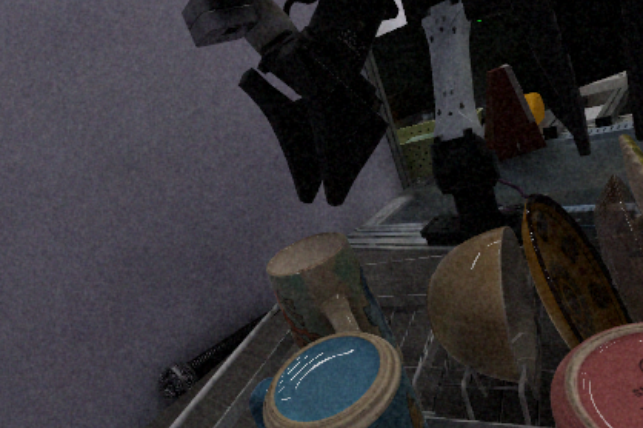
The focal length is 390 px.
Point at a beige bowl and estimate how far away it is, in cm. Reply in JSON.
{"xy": [499, 305], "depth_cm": 24.4}
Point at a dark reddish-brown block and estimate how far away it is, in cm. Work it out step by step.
Pixel: (522, 128)
Edge pixels: (486, 77), (520, 155)
Apparent size = sqrt((520 - 486)^2 + (155 - 77)^2) = 85 px
Actual size: about 20.1 cm
Distance = focal length * actual size / apparent size = 390 * 20.1 / 85 = 92.2 cm
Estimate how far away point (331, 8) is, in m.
0.318
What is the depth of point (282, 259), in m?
0.344
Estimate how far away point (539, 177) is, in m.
0.759
